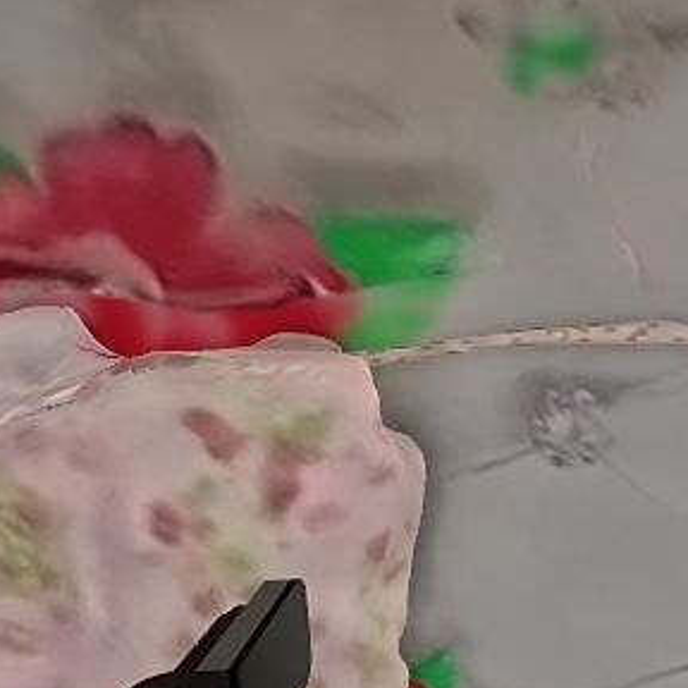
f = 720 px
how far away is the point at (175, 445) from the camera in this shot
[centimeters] 23.6 cm.
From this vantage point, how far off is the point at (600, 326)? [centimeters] 25.0 cm.
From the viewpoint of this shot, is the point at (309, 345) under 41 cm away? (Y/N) Y.
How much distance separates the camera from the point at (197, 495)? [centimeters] 23.2 cm.
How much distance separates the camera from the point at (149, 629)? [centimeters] 23.3 cm.
